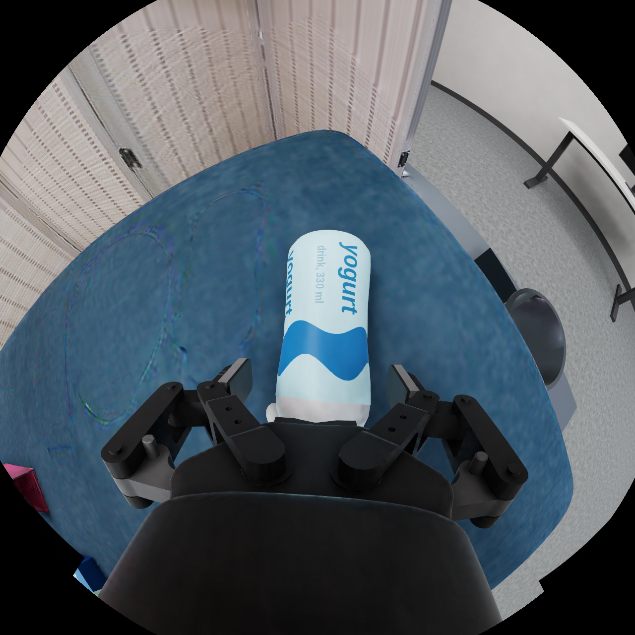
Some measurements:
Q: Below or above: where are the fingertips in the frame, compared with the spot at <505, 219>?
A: below
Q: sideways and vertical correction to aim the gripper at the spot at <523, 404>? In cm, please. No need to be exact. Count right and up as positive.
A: [22, -6]
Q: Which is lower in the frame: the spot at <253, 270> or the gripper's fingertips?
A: the gripper's fingertips
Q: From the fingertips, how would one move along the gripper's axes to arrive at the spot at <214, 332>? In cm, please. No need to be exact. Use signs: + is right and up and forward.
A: [-10, 1, 6]
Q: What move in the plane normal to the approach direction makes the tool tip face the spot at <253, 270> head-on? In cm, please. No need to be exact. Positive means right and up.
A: [-7, 6]
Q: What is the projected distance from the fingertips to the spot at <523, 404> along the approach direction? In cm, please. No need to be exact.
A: 3
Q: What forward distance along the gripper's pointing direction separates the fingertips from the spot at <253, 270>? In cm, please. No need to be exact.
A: 9
